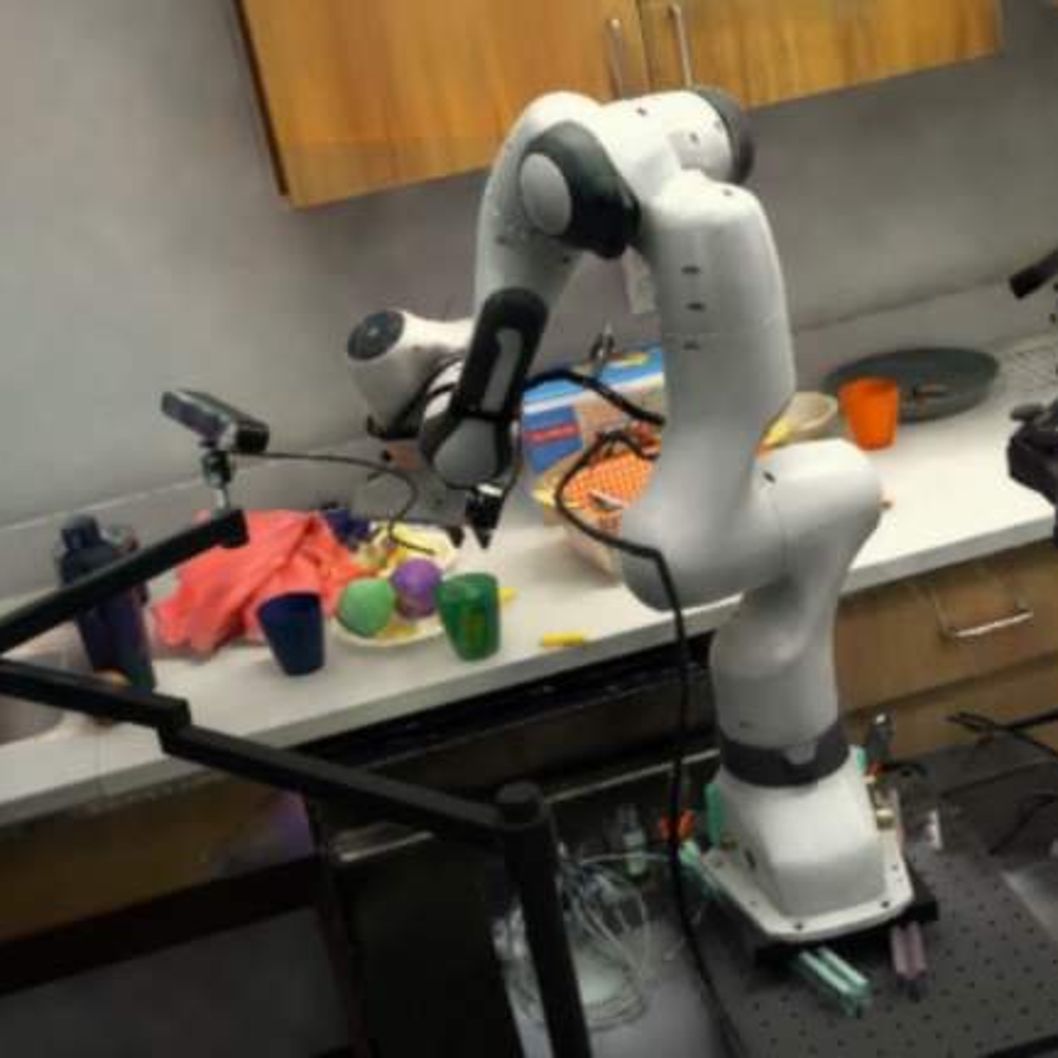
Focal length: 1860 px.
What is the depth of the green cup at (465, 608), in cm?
224.5
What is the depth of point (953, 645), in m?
2.26
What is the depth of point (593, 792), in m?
2.15
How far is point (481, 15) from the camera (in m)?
2.15
